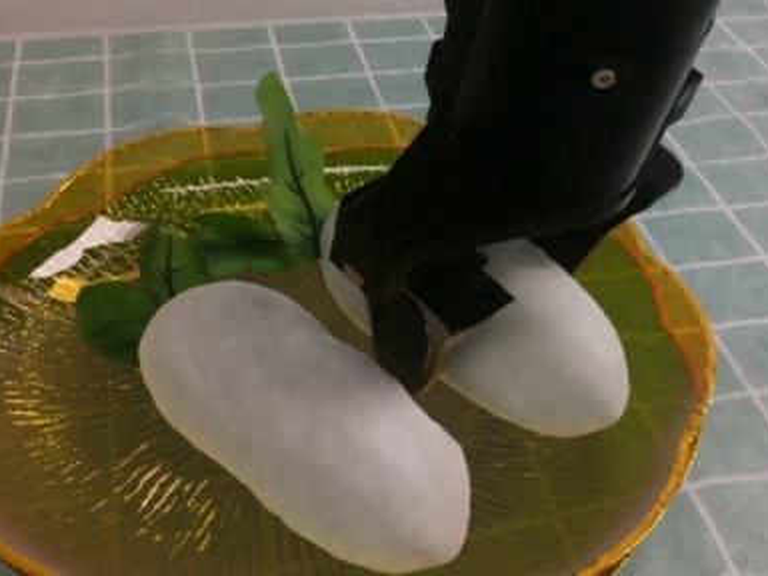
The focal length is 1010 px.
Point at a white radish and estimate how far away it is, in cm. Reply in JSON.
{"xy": [217, 371], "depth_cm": 29.4}
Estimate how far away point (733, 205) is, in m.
0.489
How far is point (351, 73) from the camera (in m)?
0.569
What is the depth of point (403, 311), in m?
0.314
